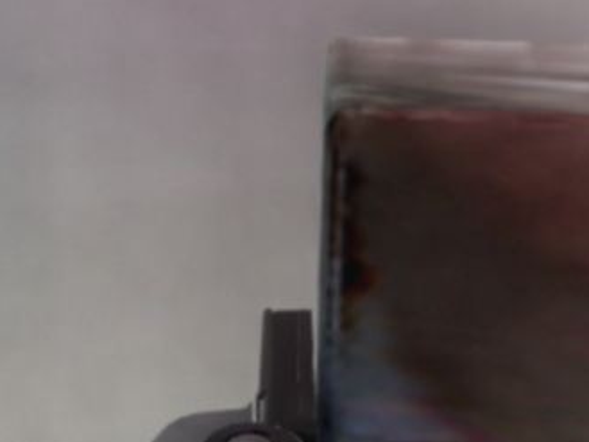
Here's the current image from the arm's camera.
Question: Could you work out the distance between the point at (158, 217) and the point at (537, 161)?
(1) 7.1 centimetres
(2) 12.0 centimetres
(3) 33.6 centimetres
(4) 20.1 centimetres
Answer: (2) 12.0 centimetres

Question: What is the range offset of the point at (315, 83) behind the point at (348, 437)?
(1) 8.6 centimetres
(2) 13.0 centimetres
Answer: (1) 8.6 centimetres

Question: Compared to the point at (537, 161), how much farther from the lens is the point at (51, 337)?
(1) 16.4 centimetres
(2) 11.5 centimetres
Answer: (2) 11.5 centimetres

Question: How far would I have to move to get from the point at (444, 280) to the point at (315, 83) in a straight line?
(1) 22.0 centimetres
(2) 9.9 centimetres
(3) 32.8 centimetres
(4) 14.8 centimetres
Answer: (2) 9.9 centimetres

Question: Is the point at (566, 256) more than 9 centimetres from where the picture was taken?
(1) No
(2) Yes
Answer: (2) Yes

